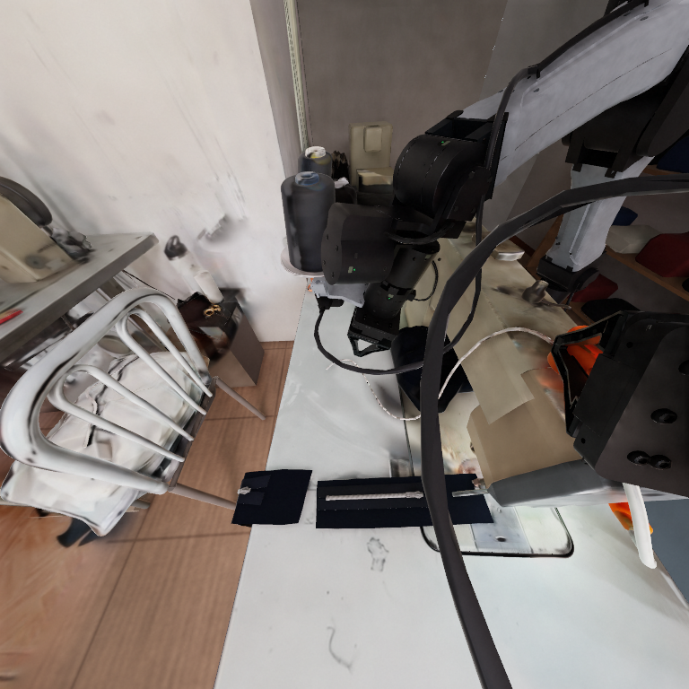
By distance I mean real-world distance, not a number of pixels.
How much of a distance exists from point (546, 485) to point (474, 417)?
95 mm

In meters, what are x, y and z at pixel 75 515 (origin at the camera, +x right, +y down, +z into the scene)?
(-0.701, 0.446, 0.554)

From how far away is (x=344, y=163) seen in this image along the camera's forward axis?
122.4 cm

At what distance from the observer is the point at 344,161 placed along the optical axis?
1.25 meters

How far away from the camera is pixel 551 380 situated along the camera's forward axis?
0.17m

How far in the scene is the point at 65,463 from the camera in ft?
1.22

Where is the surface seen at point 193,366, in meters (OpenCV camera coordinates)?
(-0.586, 0.085, 0.823)

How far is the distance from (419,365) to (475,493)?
21.0 cm

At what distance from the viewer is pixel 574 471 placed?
13.7cm

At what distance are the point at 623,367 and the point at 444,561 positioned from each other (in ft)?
0.34

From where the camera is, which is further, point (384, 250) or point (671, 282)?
point (671, 282)

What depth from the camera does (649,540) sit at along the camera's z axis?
11.6 cm

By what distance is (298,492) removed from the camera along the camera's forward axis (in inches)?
12.26

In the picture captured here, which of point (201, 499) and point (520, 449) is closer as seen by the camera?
point (520, 449)

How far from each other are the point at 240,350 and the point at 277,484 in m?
1.02

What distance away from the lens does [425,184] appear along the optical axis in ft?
0.59

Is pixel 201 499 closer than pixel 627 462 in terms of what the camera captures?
No
